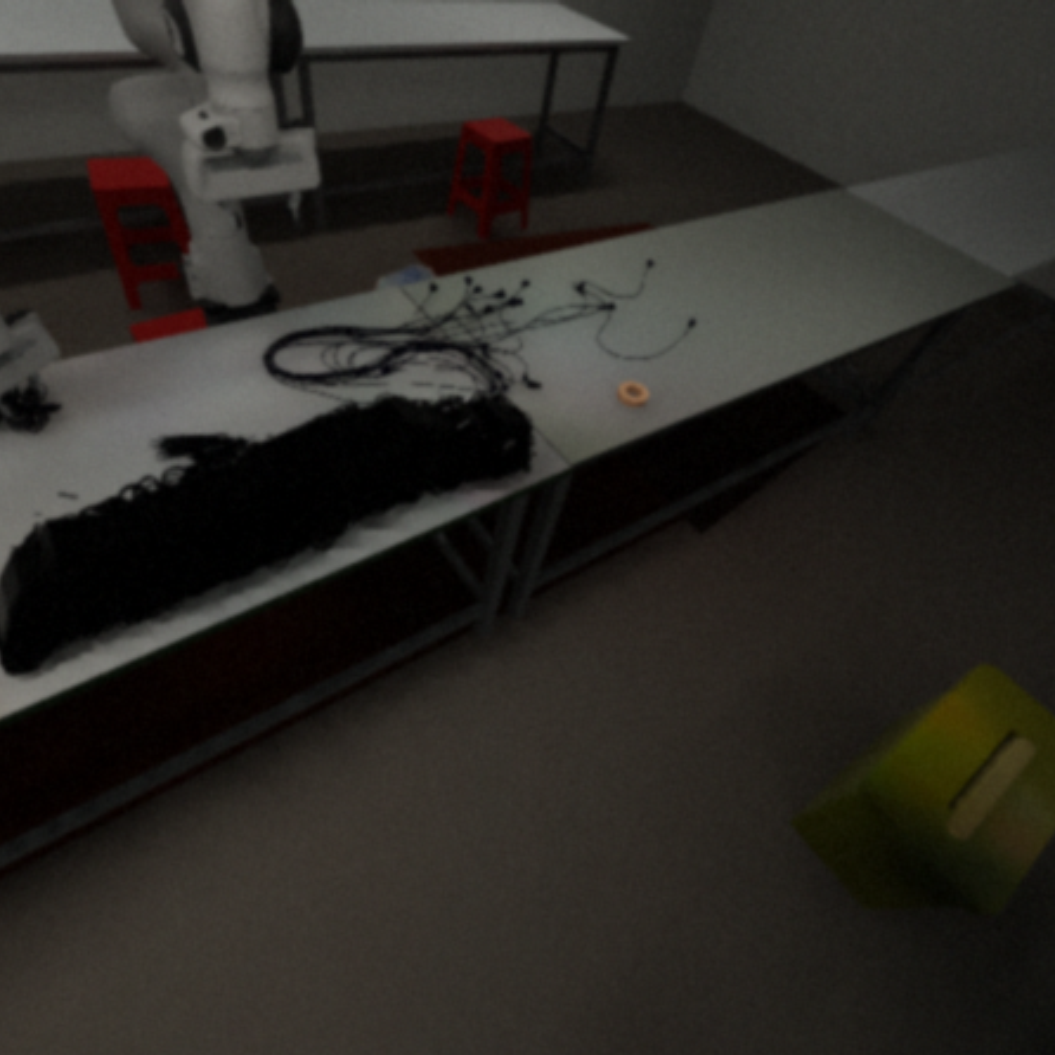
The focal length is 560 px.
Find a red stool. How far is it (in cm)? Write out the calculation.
Position in the image: (119, 183)
Opposite edges: (106, 236), (182, 213)
Size in the image = sqrt((182 - 106)**2 + (236 - 213)**2) = 79 px
Physical size ~ 30.2 cm
Distance from the camera = focal length * physical size / size in the image = 560 * 30.2 / 79 = 214.1 cm
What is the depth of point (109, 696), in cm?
147.3
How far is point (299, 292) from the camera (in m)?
2.640
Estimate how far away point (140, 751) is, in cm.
140.7
